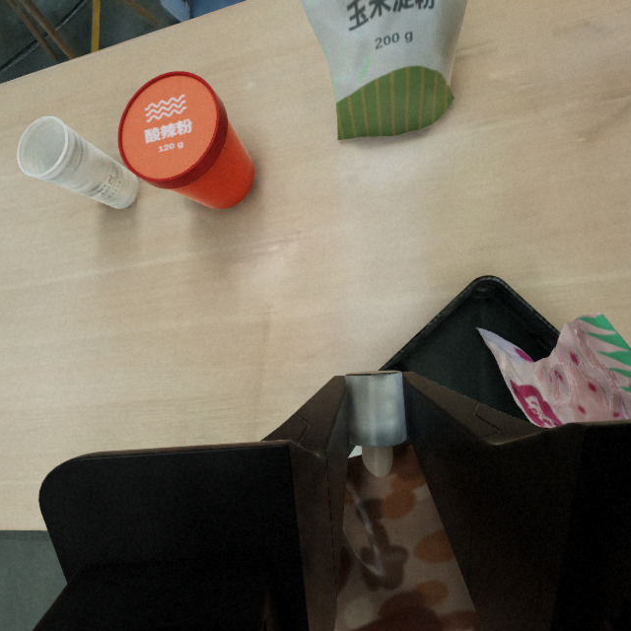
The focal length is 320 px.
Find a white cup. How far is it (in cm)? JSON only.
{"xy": [43, 152], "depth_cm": 38.1}
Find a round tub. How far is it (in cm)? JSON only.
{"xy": [211, 190], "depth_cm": 35.8}
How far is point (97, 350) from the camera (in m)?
0.433
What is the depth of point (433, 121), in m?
0.365
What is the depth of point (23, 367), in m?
0.456
